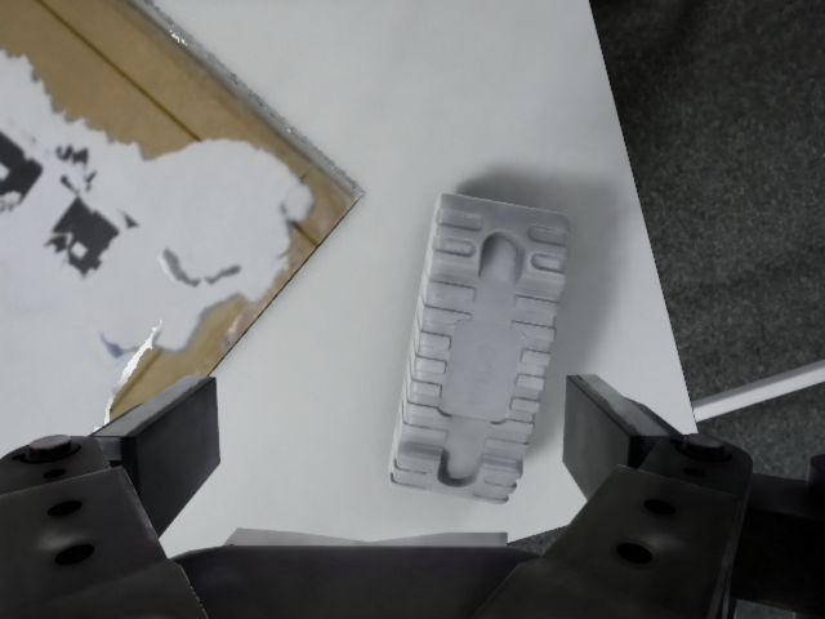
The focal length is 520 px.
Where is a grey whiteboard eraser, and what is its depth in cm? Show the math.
Position in the image: (504, 261)
Edge pixels: (455, 497), (507, 203)
Apparent size = √((507 − 455)² + (497 − 203)²) = 299 px
Actual size ≈ 13.1 cm
Depth = focal length × actual size / apparent size = 520 × 13.1 / 299 = 22.8 cm
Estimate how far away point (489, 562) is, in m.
0.052
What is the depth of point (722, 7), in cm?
90.3
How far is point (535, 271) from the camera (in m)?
0.206
